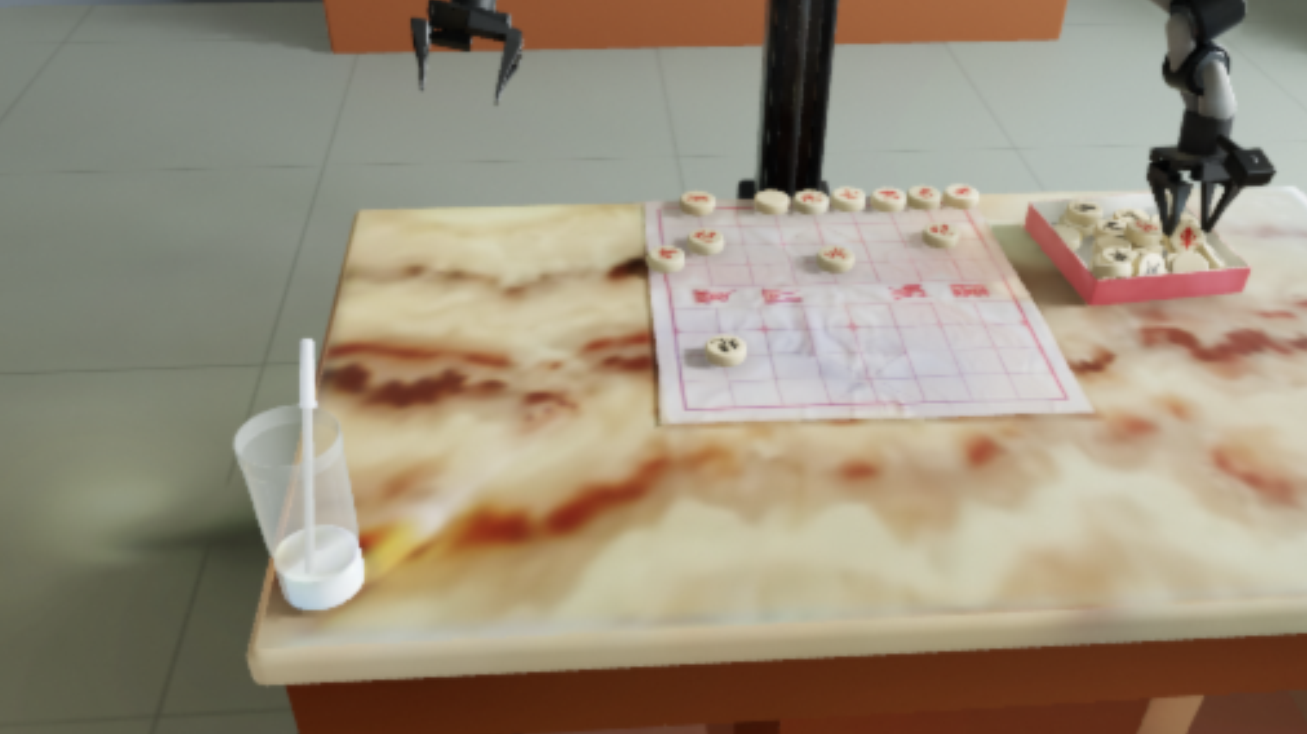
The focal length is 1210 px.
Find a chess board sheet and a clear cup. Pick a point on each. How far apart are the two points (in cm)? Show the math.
Chess board sheet: at (802, 365), depth ≈ 133.2 cm
Clear cup: at (316, 531), depth ≈ 98.8 cm
Difference across the image ≈ 46.8 cm
Depth difference = 133.2 - 98.8 = 34.4 cm
Straight-line distance = √(difference across the image² + depth difference²) = √(46.8² + 34.4²) = 58.1 cm
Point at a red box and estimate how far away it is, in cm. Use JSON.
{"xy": [1044, 220], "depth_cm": 152.4}
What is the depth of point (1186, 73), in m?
1.37
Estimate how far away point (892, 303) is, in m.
1.43
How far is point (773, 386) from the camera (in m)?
1.30
